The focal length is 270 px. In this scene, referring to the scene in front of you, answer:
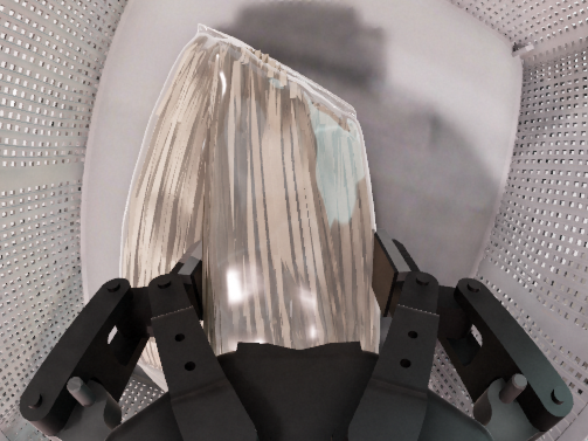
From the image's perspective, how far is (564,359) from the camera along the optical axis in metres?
0.069

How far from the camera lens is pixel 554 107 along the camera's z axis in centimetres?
9.8

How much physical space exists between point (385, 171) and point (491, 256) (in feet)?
0.302

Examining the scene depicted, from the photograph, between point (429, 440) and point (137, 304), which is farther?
point (137, 304)

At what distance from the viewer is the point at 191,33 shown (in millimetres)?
121

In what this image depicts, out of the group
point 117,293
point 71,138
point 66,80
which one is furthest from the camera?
point 71,138

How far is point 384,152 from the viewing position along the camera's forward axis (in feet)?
0.449

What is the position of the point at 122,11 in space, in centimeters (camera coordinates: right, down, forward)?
(-11.0, -13.3, 11.2)

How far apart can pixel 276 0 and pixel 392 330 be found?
0.537 feet

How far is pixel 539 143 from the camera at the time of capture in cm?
11.1

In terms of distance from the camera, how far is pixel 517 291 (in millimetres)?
114

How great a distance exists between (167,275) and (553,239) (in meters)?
0.180

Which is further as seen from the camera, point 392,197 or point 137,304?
point 392,197

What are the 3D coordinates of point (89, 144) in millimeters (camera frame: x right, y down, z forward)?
(-129, -48, 133)

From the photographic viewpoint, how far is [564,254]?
8.7 cm

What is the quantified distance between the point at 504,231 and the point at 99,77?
0.271 m

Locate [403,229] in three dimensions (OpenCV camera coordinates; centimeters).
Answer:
(6.3, 0.5, 14.6)

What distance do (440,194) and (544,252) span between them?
7.1cm

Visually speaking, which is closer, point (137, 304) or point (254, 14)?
point (137, 304)

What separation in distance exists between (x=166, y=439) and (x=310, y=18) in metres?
0.178

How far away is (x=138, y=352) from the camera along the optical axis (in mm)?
77

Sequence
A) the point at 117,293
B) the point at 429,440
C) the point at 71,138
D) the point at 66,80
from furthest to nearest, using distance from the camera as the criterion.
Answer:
the point at 71,138 > the point at 66,80 > the point at 117,293 > the point at 429,440

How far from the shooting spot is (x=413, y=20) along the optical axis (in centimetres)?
11.9
